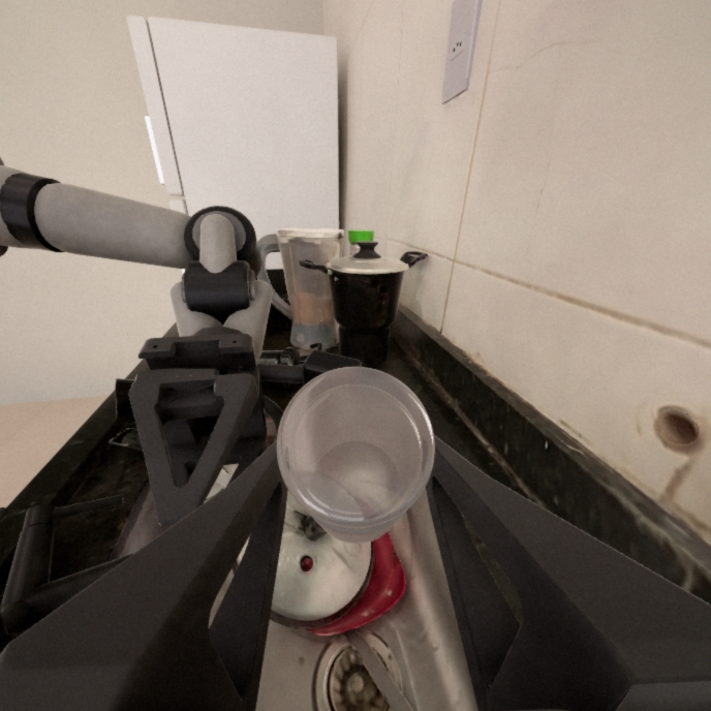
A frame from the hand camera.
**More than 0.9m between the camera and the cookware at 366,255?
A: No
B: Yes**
A

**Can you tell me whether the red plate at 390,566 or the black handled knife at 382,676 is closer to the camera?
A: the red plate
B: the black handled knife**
B

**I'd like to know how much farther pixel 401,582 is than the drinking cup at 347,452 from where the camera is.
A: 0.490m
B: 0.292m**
B

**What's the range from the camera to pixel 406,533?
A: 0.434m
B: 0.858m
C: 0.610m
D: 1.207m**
A

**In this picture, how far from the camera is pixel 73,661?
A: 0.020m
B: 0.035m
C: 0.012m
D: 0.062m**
B

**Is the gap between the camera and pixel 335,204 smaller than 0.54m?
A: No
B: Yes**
A

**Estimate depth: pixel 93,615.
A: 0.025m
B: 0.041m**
B

